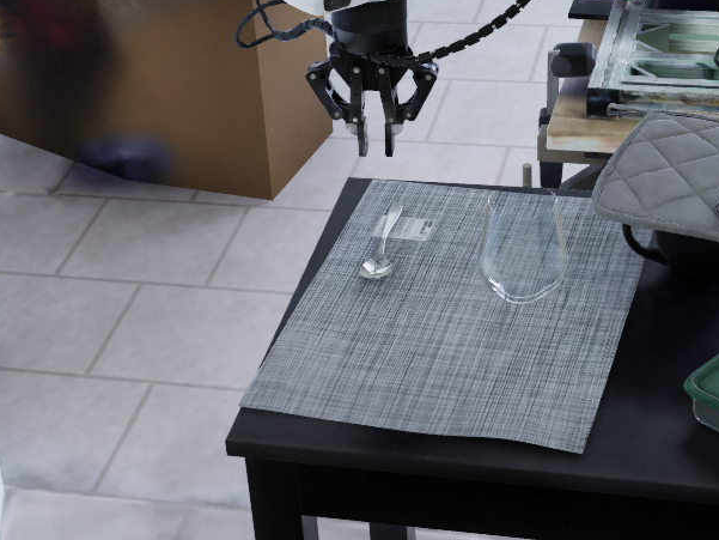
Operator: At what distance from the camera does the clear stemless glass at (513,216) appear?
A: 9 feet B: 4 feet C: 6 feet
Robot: C
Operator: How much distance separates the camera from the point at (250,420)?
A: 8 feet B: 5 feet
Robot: B
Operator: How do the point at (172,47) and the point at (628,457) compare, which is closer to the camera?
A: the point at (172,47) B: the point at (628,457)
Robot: B
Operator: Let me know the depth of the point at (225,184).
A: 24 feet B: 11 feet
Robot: B
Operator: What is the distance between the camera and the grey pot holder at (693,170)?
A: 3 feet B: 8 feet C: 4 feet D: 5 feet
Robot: D
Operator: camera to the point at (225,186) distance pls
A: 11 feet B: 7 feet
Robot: A
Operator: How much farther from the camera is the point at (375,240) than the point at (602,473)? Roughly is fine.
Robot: 1 foot.
